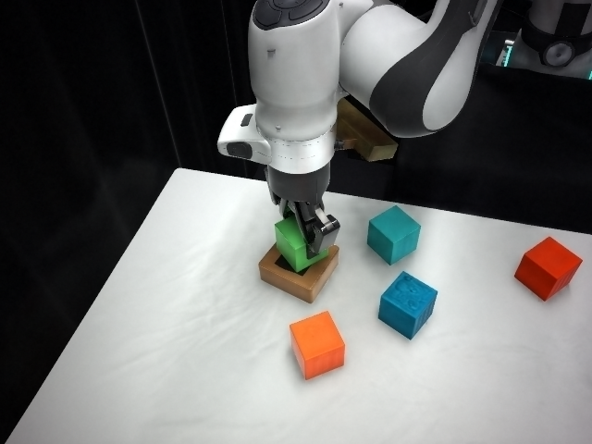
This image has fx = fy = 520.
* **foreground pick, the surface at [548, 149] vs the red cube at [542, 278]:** The red cube at [542, 278].
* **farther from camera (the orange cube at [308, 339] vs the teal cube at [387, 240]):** The teal cube.
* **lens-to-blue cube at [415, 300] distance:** 66 cm.
